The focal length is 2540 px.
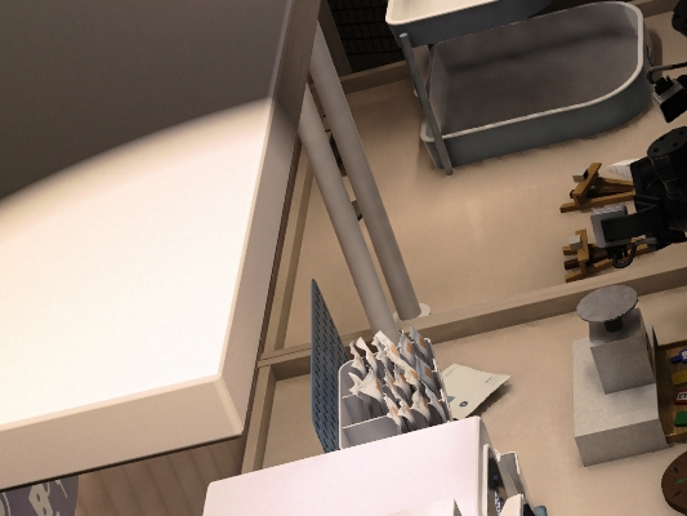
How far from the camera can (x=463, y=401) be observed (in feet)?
10.730

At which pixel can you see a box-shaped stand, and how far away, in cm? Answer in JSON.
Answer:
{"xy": [625, 418], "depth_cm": 306.8}

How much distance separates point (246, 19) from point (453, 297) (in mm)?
1625

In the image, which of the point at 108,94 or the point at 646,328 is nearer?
the point at 108,94

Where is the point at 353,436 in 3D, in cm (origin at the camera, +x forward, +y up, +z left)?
(275.5, -19.3, -1.1)

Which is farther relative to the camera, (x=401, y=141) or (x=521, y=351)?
(x=401, y=141)

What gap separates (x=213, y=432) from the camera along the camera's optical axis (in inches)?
60.23

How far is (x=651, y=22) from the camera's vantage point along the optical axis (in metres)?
4.078

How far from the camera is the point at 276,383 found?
3.486 m

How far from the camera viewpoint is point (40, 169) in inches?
72.20

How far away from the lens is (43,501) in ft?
7.043

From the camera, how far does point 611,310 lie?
10.098ft

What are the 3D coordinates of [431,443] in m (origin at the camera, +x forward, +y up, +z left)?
(2.585, -0.188, -0.089)

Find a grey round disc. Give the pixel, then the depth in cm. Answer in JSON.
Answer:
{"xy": [605, 307], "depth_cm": 308.7}

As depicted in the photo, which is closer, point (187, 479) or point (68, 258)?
point (68, 258)

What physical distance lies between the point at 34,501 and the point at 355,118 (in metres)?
2.061

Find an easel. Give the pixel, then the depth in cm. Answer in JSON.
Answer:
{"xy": [620, 195], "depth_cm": 361.6}

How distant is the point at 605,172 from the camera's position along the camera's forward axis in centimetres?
370.7

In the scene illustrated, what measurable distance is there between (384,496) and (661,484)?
1.869 feet

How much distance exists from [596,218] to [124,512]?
64.0cm
